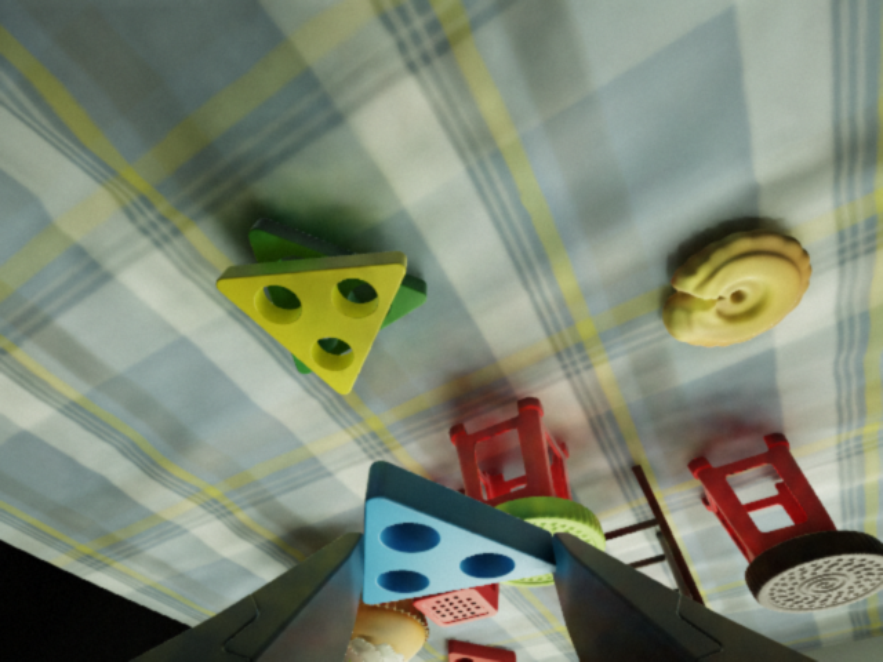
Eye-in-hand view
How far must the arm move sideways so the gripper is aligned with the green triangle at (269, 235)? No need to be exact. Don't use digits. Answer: five centimetres left
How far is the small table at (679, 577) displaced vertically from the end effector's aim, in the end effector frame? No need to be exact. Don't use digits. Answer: six centimetres down
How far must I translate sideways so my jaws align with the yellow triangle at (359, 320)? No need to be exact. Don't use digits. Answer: three centimetres left
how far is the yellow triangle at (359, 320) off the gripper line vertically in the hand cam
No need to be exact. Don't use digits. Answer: five centimetres up
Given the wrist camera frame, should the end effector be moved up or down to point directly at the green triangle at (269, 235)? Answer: up
